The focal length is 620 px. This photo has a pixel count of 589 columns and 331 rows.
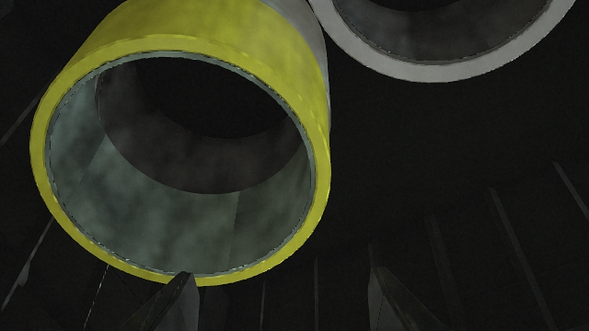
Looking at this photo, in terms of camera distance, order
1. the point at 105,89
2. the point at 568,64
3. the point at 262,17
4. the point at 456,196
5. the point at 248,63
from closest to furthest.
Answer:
the point at 248,63 < the point at 262,17 < the point at 105,89 < the point at 568,64 < the point at 456,196

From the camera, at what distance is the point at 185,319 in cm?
12.9

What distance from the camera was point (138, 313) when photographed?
112mm

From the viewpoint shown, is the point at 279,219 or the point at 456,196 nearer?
the point at 279,219

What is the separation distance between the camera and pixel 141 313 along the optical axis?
0.112 meters

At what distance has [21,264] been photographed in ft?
0.668

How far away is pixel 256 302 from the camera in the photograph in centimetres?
32.8

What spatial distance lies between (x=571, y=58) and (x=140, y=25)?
188mm

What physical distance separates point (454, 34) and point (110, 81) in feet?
0.422

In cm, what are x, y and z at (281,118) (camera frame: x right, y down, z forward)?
(-0.6, -2.2, 28.3)

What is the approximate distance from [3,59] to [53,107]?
0.279 ft

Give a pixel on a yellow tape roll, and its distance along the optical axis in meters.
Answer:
(77, 196), 0.198 meters

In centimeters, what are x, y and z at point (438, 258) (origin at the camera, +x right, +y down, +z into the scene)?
(6.5, 4.2, 28.2)

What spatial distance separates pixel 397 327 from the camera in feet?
0.359

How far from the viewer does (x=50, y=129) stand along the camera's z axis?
17.5 centimetres

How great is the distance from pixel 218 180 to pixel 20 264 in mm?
85

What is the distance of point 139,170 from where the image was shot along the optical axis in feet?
0.796

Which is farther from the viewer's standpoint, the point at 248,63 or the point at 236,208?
the point at 236,208
